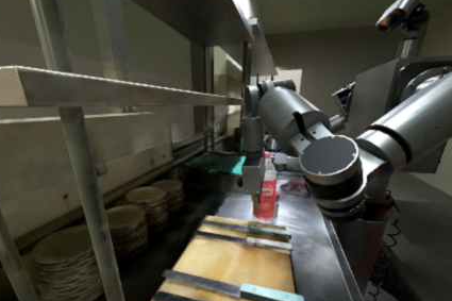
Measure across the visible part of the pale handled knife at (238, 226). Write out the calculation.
Real size ≈ 30.2 cm
Endpoints: (197, 220), (291, 235)
Size in the image = √((291 - 197)² + (235 - 220)²) = 95 px
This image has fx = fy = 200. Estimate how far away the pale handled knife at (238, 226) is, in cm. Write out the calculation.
Distance from the camera = focal length × real size / size in the image = 200 × 30.2 / 95 = 63.6 cm
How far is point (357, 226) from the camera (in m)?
0.77
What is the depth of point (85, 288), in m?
0.46
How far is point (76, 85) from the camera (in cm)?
21.1
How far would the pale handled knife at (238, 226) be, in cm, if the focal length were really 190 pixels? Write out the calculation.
Distance from the camera = focal length × real size / size in the image = 190 × 30.2 / 95 = 60.4 cm
